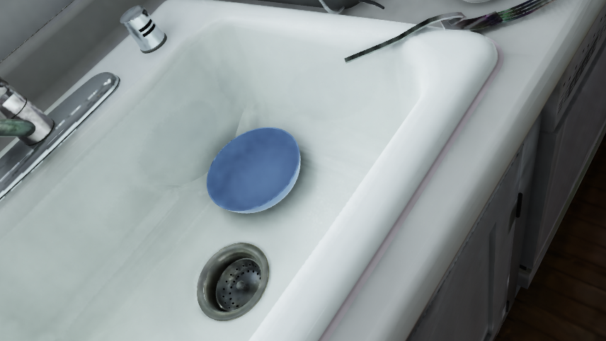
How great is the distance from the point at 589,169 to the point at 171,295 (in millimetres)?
1237

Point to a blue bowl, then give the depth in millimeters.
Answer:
[233,177], 682 millimeters

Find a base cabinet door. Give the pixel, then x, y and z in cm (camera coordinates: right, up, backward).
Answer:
(484, 305), at (33.9, -25.2, -78.3)

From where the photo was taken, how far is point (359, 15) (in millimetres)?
519

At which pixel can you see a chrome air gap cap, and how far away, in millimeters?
[134,17], 588 millimeters

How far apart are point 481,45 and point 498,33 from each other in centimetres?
4.2

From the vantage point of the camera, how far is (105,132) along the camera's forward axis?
565 millimetres

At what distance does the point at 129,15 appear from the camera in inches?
23.41

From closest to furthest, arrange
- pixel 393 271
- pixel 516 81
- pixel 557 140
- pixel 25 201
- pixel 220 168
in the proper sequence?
pixel 393 271
pixel 516 81
pixel 25 201
pixel 557 140
pixel 220 168

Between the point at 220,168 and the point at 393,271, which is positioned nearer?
the point at 393,271

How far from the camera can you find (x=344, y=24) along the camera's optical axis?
48.6 cm

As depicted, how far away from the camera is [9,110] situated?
50.4 centimetres

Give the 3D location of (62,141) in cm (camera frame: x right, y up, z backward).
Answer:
(-31.9, 3.9, -55.4)

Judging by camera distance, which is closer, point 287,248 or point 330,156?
point 287,248

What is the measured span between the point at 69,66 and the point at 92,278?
0.333 metres

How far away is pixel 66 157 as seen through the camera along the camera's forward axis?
543 millimetres

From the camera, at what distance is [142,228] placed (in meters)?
0.638

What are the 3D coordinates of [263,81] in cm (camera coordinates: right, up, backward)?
(-6.2, 13.8, -65.6)

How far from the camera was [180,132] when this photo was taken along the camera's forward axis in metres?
0.648

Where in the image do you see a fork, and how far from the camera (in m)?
(486, 21), 0.430 m

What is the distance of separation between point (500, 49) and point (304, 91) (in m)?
0.272
